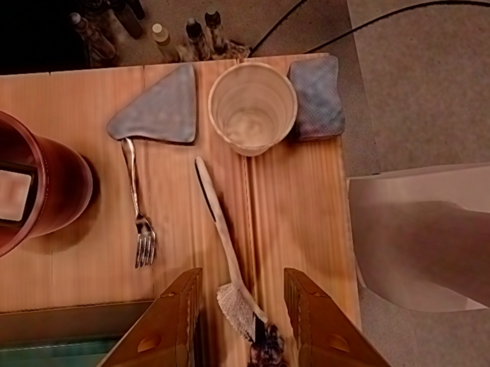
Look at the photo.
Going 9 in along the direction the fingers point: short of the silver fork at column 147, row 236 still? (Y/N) N
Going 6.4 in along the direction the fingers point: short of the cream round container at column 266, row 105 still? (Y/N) N
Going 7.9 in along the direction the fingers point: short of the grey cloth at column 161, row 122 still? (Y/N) N
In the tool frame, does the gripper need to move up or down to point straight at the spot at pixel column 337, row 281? down
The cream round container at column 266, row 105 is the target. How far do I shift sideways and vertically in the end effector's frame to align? 1.2 in to the right, 7.7 in up
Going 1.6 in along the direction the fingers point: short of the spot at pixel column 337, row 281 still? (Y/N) Y
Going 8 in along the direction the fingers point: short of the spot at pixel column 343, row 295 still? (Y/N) N
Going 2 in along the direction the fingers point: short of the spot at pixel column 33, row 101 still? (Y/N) Y
